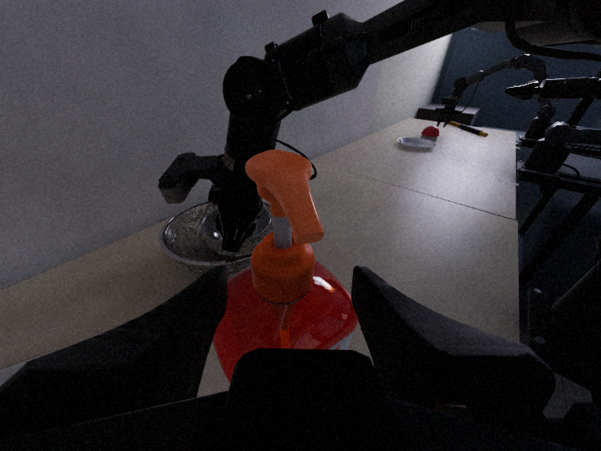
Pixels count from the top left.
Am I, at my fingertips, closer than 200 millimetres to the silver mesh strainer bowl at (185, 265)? No.
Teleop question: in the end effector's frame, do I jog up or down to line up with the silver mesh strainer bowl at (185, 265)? Down.
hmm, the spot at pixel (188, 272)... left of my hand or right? Left.
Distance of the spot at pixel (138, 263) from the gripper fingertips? 442 millimetres.
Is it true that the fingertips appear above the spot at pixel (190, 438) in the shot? Yes.
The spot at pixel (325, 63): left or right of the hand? Right.
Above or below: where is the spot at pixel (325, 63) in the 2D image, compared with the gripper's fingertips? Above.
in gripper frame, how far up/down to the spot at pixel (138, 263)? Down by 153 millimetres.
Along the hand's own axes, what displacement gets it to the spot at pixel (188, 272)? Left by 197 millimetres; down by 161 millimetres; forward by 261 millimetres.
